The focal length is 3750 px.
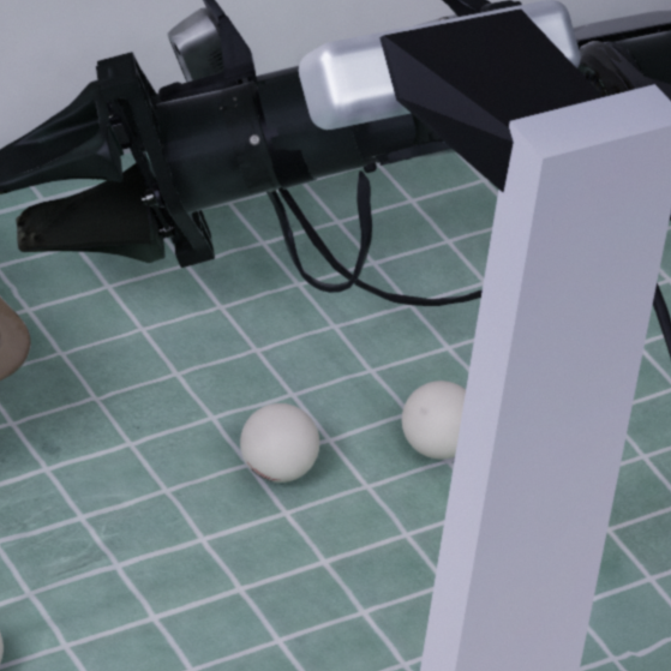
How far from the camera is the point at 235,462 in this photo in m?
1.913

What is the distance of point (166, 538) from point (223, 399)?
11.3 cm

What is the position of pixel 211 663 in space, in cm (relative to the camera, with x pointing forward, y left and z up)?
(180.2, 5.9, -15.7)

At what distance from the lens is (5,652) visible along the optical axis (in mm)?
1793

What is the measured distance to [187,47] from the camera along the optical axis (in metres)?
1.912

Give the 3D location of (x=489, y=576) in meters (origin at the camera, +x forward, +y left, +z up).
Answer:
(1.219, -0.050, -0.078)

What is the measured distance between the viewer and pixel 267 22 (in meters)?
2.109

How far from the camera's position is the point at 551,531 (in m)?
1.220

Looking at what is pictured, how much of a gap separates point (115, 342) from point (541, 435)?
2.667 feet

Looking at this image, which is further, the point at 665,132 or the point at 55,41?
the point at 55,41

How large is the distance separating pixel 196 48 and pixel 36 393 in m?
0.198

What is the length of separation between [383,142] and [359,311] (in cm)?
18.9

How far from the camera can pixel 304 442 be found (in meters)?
1.883

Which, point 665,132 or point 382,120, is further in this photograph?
point 382,120

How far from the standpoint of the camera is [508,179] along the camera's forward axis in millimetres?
1131

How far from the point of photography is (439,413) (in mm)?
1904

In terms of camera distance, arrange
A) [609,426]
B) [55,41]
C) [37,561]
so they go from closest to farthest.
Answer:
[609,426] < [37,561] < [55,41]

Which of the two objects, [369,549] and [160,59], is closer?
[369,549]

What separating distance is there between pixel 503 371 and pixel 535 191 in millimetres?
71

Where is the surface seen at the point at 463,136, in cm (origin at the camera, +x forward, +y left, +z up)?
(113.6, -3.9, 6.0)

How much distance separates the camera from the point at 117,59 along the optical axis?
1831 mm

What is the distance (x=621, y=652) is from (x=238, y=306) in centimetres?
31.3

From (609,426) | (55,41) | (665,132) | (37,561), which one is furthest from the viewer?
(55,41)
